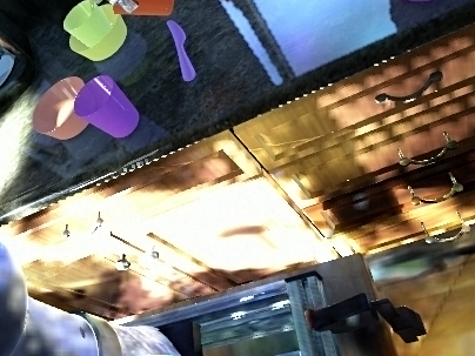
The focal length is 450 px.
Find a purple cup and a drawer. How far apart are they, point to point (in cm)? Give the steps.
Purple cup: pixel (114, 120), depth ≈ 69.1 cm
Drawer: pixel (412, 193), depth ≈ 91.0 cm
Difference across the image ≈ 57.6 cm
Depth difference = 91.0 - 69.1 = 21.9 cm
Total distance = sqrt(difference across the image^2 + depth difference^2) = sqrt(57.6^2 + 21.9^2) = 61.6 cm
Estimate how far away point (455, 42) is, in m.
0.609
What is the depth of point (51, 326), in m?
0.412
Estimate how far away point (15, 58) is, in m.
1.026
